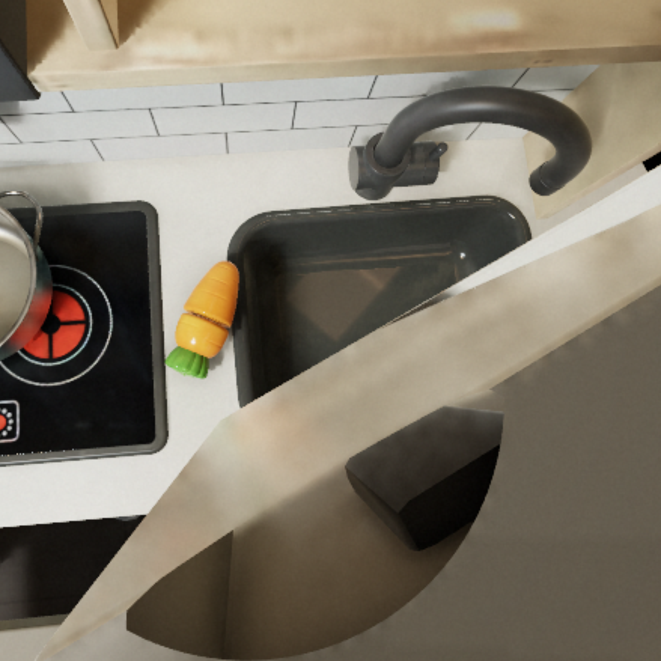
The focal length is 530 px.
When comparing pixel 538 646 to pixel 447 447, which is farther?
pixel 447 447

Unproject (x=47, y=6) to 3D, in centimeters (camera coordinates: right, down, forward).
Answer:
(-8.1, -9.2, 13.9)

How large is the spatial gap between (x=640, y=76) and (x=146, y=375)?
14.50 inches

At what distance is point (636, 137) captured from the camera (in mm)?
333

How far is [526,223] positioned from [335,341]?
182 millimetres

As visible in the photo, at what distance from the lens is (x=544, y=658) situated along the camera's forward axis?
0.054 feet

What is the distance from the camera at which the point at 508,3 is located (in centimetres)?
16.0

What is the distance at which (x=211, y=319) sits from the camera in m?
0.368

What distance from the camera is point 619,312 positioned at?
0.018m

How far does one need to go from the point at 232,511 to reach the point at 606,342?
0.54 inches

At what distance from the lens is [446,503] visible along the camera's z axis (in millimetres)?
34

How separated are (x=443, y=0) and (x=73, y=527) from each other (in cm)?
95.3

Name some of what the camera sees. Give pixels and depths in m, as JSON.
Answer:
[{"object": "carrot", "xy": [205, 301], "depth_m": 0.361}, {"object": "faucet", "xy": [536, 115], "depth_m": 0.299}]

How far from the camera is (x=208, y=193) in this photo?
407 millimetres

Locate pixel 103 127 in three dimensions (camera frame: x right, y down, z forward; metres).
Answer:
(-0.160, -0.142, 0.349)

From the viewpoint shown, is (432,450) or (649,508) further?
(432,450)

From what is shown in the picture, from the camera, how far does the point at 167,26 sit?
0.471 feet
